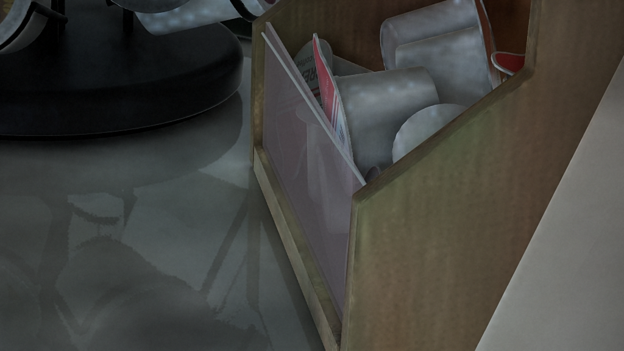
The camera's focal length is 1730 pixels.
Compute the depth of point (618,269) in camera coordinates. In inches, please. Tell me briefly.
=> Estimated at 8.9 inches.
Say how far point (249,6) is from point (172,172). In inches, please. Tell me briefly.
=> Roughly 3.0 inches.
Does point (613,38) appear deeper in the image than point (140,189)? (Y/N)
=> N.
Is point (451,190) at a shallower depth than point (249,6)? (Y/N)
=> Y.
In three-dimensional space, how far apart are point (140,189) and point (613,38)? In inches, please. Tell me briefly.
=> ~7.8 inches
